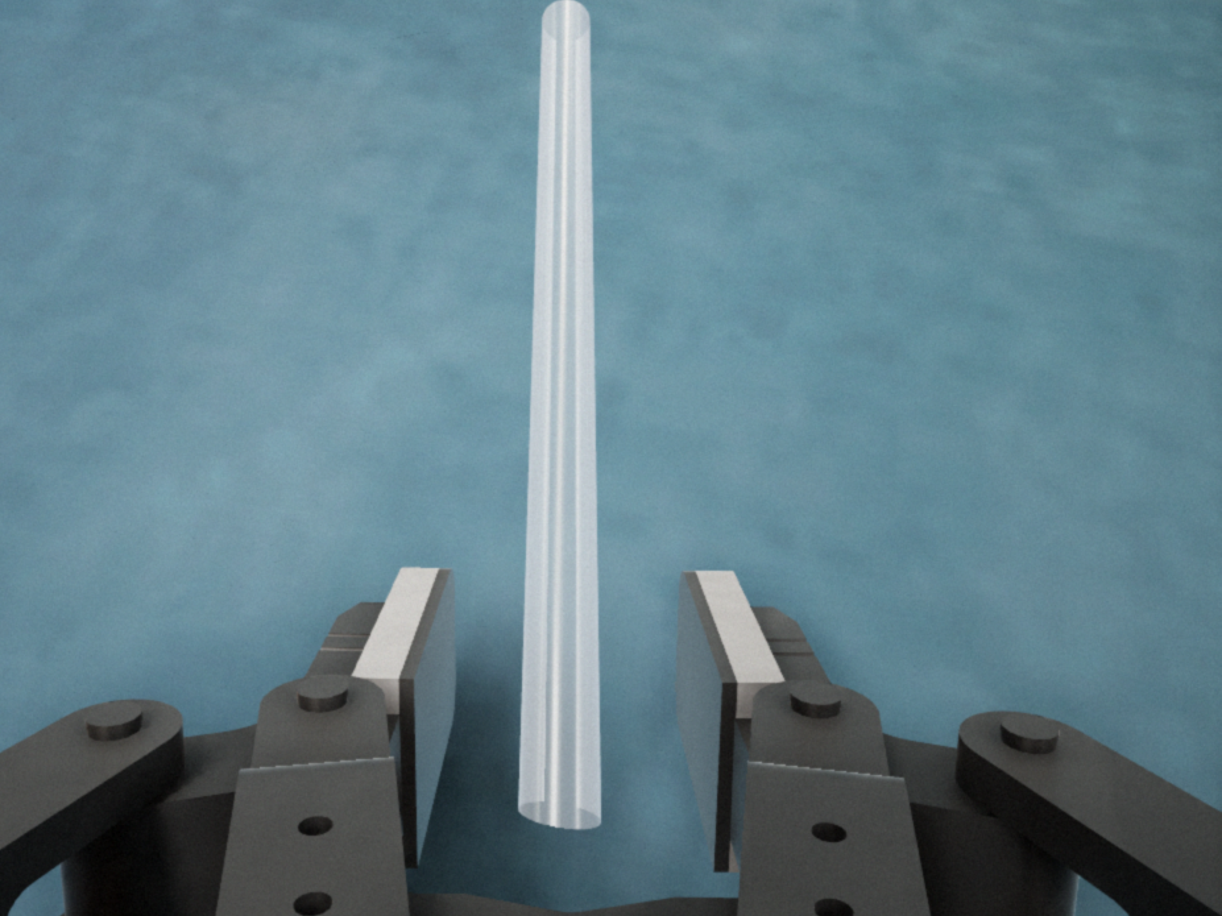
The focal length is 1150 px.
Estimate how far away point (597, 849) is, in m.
0.154
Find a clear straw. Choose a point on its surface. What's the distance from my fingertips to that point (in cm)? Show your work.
Where the fingertips would meet: pixel (566, 656), depth: about 15.2 cm
Clear straw: pixel (562, 173), depth: about 22.2 cm
Ahead = object depth - fingertip depth = 22.2 - 15.2 = 7.0 cm
Right of the fingertips: about 0.0 cm
Down from the fingertips: about -7.8 cm
Distance = sqrt(ahead^2 + right^2 + down^2) = sqrt(7.0^2 + 0.0^2 + (-7.8)^2) = 10.5 cm
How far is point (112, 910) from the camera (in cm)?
10.4
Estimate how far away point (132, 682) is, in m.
0.169
